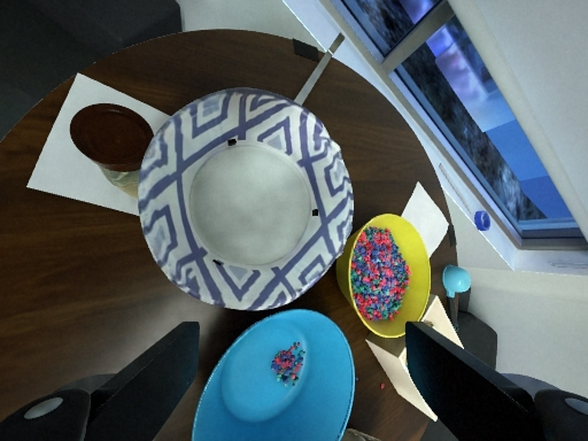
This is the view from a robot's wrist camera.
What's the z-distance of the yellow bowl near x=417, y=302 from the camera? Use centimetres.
31.5 cm
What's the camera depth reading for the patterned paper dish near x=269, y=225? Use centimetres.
17.2 cm
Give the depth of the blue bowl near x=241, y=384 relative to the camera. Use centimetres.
23.8 cm
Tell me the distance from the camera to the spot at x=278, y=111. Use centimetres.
14.6 cm
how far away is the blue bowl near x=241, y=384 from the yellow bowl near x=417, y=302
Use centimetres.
28.4 cm
